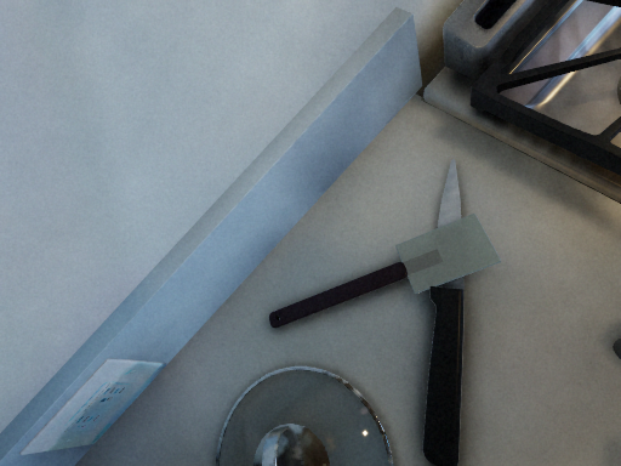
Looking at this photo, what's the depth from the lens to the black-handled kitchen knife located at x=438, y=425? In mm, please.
313 millimetres.

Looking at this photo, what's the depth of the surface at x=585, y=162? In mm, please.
347 millimetres.

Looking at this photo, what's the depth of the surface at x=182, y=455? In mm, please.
398 millimetres.

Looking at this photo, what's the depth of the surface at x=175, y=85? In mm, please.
273 millimetres.

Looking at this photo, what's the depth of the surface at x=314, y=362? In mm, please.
384 millimetres.

